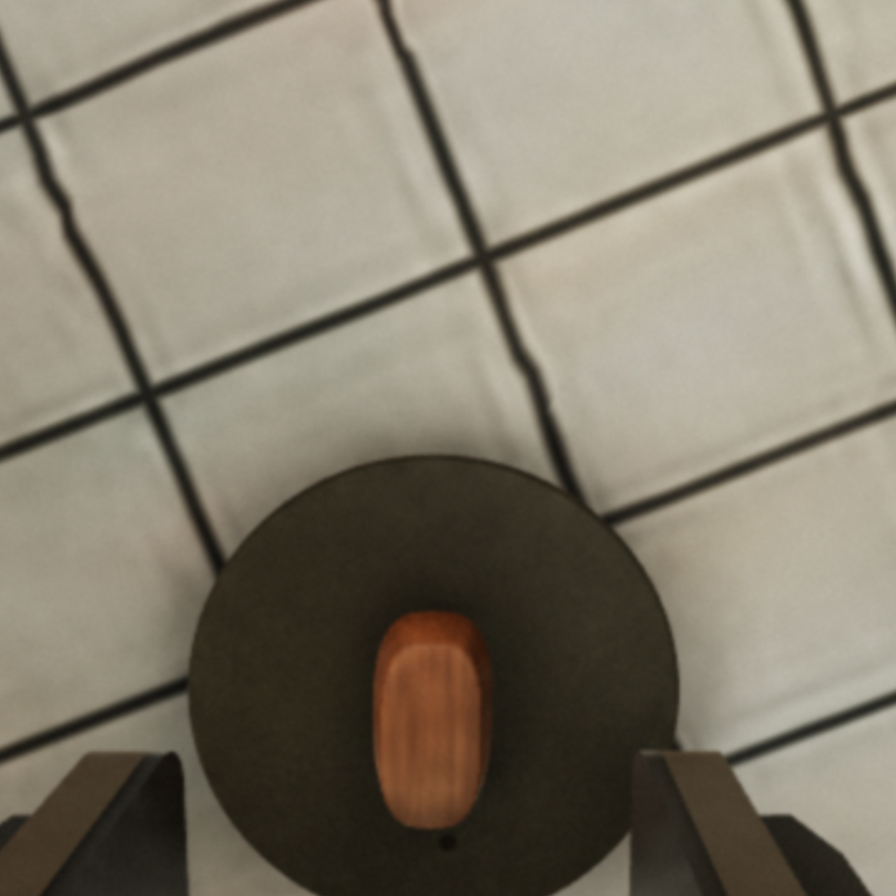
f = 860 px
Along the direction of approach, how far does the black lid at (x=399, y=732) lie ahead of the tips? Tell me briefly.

Approximately 2.4 cm.

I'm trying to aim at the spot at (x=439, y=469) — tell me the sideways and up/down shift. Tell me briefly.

About 0.2 cm right and 2.9 cm up.

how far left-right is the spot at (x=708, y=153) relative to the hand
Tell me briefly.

My estimate is 3.6 cm right.

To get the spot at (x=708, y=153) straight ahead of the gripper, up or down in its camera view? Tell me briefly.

Shift up.

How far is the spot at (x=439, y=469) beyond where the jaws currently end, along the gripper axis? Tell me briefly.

3.3 cm from the fingertips.

